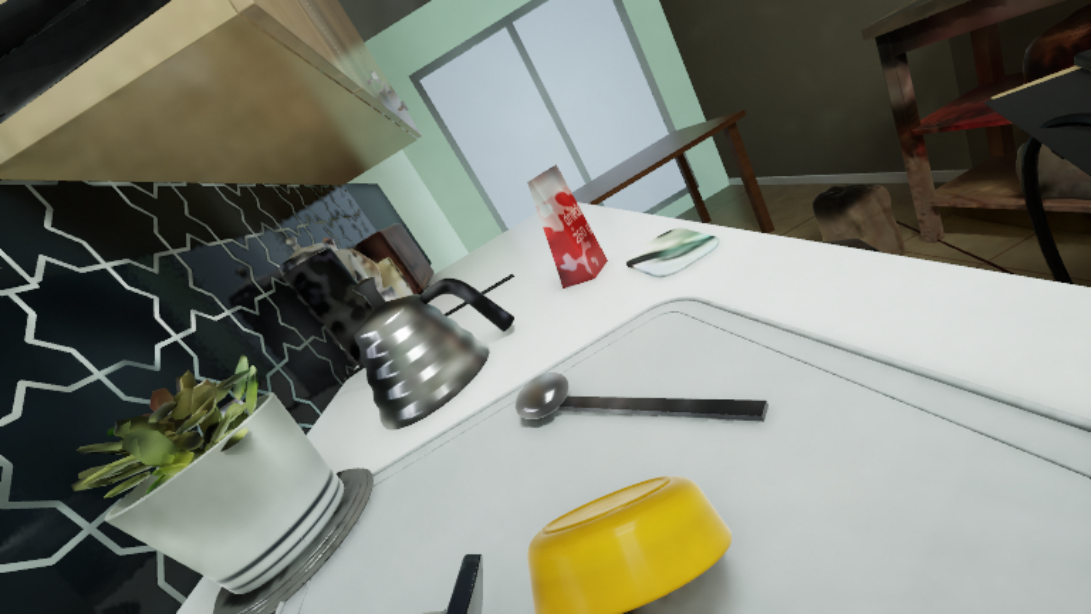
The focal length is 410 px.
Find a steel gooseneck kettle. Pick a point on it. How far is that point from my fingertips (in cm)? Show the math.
Where the fingertips would meet: pixel (532, 574), depth ≈ 15.8 cm
Steel gooseneck kettle: pixel (432, 364), depth ≈ 45.6 cm
Forward = object depth - fingertip depth = 45.6 - 15.8 = 29.8 cm
Right of the fingertips ≈ -12.1 cm
Down from the fingertips ≈ -4.0 cm
Straight-line distance = sqrt(forward^2 + right^2 + down^2) = sqrt(29.8^2 + (-12.1)^2 + (-4.0)^2) = 32.4 cm
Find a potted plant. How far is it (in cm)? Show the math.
Position in the image: (210, 499)
Edge pixels: (152, 412), (276, 574)
Apparent size = sqrt((276 - 152)^2 + (574 - 412)^2) = 204 px
Actual size ≈ 14.7 cm
Depth = focal length * actual size / apparent size = 410 * 14.7 / 204 = 29.5 cm
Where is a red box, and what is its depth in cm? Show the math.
Position in the image: (564, 213)
Edge pixels: (549, 168), (587, 281)
Apparent size = sqrt((587 - 549)^2 + (281 - 168)^2) = 119 px
Actual size ≈ 15.5 cm
Depth = focal length * actual size / apparent size = 410 * 15.5 / 119 = 53.4 cm
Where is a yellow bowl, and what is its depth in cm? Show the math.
Position in the image: (672, 523)
Edge pixels: (531, 589), (715, 510)
Apparent size = sqrt((715 - 531)^2 + (589 - 510)^2) = 200 px
Actual size ≈ 6.9 cm
Depth = focal length * actual size / apparent size = 410 * 6.9 / 200 = 14.1 cm
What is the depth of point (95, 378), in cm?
40.6
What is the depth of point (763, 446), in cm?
19.8
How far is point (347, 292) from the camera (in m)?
0.79
